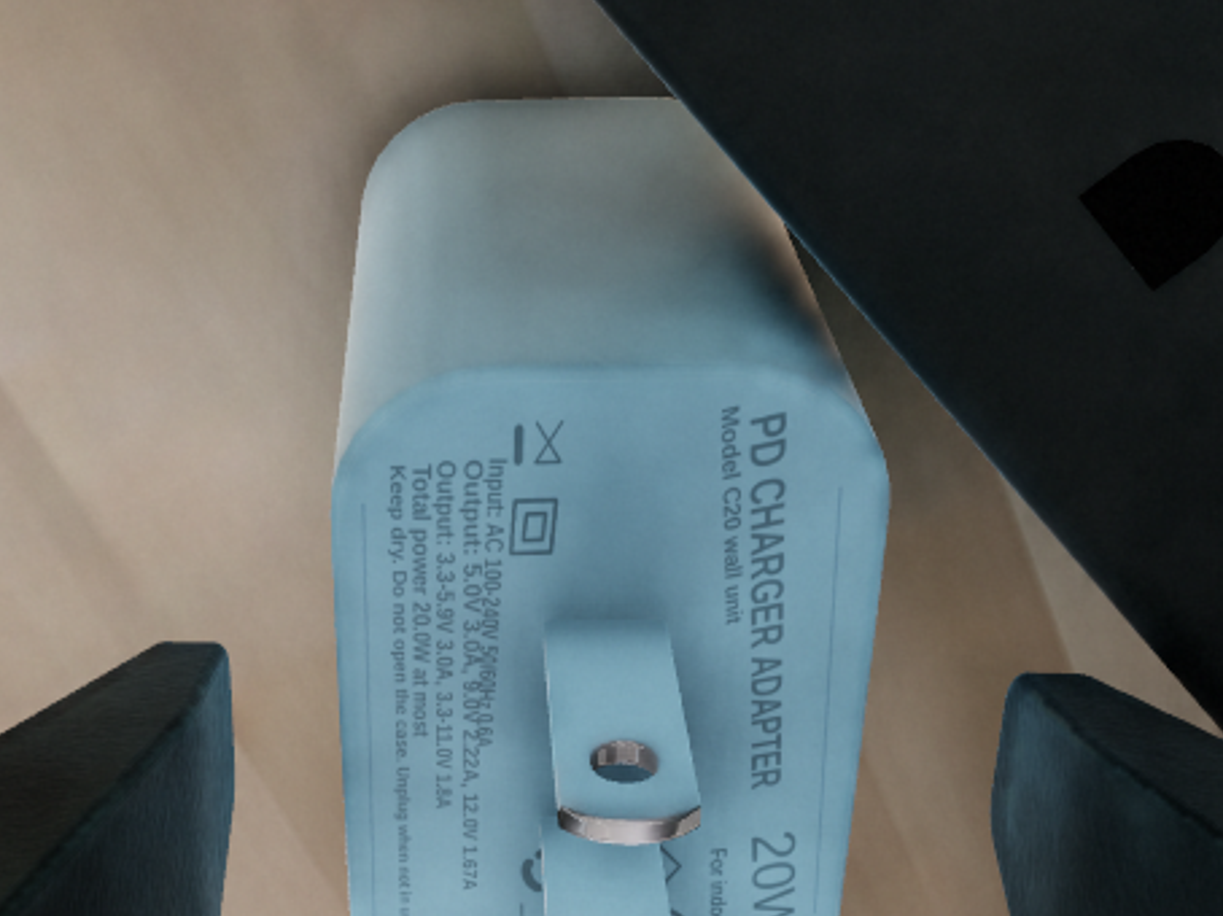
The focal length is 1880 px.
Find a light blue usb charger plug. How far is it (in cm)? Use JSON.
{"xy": [583, 664], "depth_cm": 9.3}
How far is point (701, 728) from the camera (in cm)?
10.0
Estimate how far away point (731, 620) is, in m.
0.096
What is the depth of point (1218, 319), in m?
0.089
